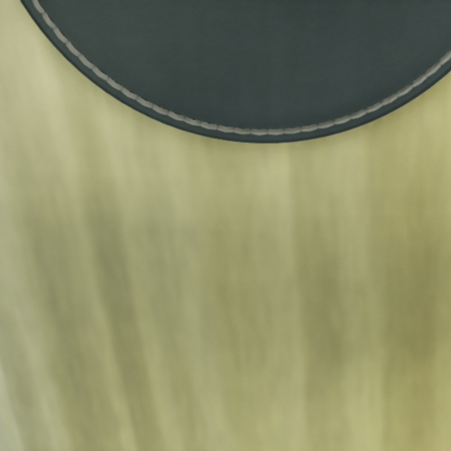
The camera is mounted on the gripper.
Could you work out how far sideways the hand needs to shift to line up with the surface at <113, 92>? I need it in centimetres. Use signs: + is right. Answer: -4.3
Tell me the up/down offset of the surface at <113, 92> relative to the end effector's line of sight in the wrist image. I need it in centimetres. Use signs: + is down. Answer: -0.3
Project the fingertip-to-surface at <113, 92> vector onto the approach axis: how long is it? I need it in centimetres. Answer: 8.2
